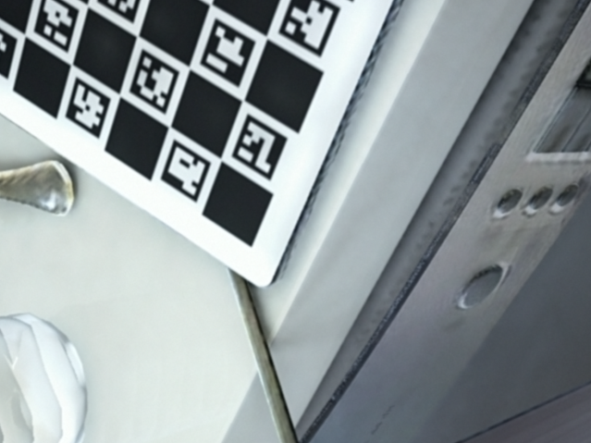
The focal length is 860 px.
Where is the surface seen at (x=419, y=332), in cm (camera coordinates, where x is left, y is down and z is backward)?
(-4.6, 4.2, -32.0)

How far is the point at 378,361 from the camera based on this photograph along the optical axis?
0.32 metres

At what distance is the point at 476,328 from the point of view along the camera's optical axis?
13.95 inches

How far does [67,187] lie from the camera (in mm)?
345

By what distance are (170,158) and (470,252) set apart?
0.354 feet

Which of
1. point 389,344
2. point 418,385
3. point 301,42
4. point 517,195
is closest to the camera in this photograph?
point 301,42

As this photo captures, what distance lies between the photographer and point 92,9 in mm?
269

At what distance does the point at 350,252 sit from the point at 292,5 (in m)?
0.08

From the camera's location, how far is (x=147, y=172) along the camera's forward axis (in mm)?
275

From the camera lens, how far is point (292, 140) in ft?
0.81

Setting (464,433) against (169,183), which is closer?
(169,183)

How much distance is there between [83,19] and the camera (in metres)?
0.27

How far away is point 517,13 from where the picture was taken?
241 millimetres

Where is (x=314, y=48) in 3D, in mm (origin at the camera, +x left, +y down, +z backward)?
(-5, -47, -236)

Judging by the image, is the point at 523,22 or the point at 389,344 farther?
the point at 389,344

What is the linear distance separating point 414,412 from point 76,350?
0.15 meters

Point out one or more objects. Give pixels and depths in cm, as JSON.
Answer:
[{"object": "metal fork", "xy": [42, 185], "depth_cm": 35.8}]

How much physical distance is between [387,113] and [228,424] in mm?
124
